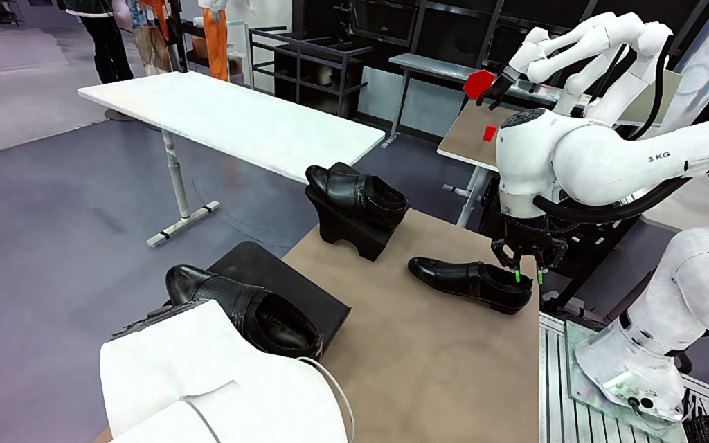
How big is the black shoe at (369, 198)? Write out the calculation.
True span ~ 27.3 cm
Endpoints: (307, 168), (404, 216)
Span in pixels = sqrt((404 - 307)**2 + (216 - 168)**2) = 108 px
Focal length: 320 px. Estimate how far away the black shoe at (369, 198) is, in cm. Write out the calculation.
Depth = focal length * true span / span in pixels = 320 * 27.3 / 108 = 80.9 cm
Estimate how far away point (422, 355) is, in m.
0.628
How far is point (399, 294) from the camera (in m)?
0.743
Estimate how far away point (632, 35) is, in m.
1.290
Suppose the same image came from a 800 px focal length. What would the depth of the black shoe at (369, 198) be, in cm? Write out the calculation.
Depth = focal length * true span / span in pixels = 800 * 27.3 / 108 = 202.2 cm
